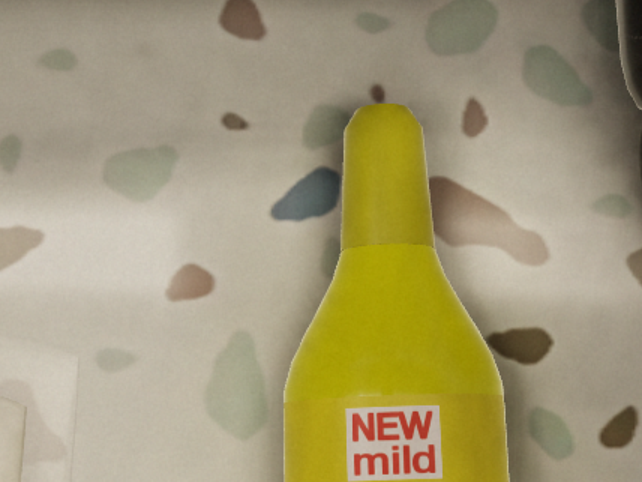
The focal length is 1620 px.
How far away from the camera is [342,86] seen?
329 mm

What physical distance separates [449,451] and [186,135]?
8.8cm

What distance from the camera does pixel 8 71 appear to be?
334 millimetres

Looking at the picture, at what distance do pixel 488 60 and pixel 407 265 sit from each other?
0.054 metres

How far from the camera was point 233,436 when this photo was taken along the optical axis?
319 mm

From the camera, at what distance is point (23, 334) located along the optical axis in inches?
12.80

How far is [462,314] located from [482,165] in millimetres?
38

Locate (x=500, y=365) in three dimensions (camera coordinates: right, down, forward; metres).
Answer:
(0.035, 0.025, 0.318)

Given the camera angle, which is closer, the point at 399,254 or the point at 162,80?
the point at 399,254

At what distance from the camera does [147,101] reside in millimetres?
331

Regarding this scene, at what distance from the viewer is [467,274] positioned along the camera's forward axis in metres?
0.322

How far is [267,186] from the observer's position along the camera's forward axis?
1.072 ft

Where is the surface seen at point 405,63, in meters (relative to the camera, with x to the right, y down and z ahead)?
(0.017, -0.036, 0.329)

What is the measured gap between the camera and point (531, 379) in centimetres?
31.7

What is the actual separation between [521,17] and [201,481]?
0.114 m

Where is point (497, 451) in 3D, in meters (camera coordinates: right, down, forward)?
(0.032, 0.038, 0.294)

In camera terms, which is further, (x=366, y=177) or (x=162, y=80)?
(x=162, y=80)

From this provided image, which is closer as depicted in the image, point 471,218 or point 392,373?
point 392,373

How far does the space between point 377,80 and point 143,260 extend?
60 millimetres

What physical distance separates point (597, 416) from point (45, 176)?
121mm

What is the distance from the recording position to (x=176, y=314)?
0.324 m
